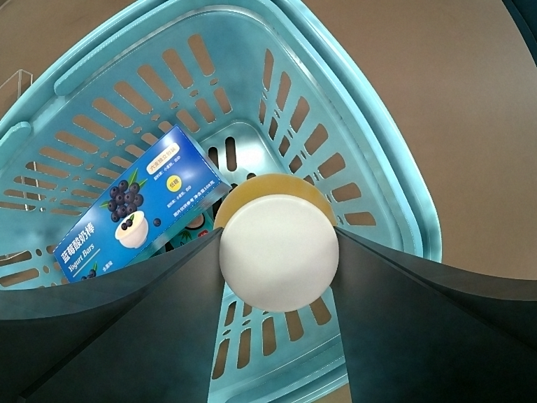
> Am I, at my fingertips, closer than 8 centimeters to the blue box @ <144, 220>?
nope
> How far is the light blue plastic basket @ <79, 70> displaced sideways from the gripper fingers, in cm?
11.2 centimeters left
> At what distance from the camera does the light blue plastic basket @ <79, 70> appear, in cm?
about 11.9 centimeters
